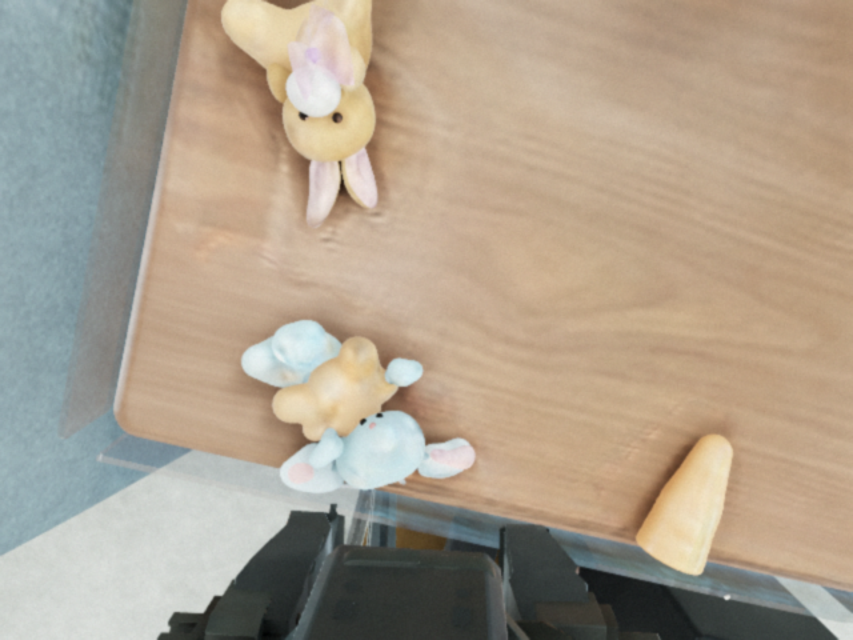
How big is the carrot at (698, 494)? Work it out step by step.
True span ≈ 6.0 cm
Edge pixels: (664, 563), (726, 440)
Span in the image = sqrt((726 - 664)^2 + (563 - 440)^2) = 138 px
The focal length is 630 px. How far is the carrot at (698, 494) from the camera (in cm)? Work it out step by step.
Distance = focal length * true span / span in the image = 630 * 6.0 / 138 = 27.4 cm
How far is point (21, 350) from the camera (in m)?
0.257
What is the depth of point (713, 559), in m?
0.306
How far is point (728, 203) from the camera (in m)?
0.277
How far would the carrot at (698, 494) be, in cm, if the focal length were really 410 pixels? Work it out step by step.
Distance = focal length * true span / span in the image = 410 * 6.0 / 138 = 17.8 cm
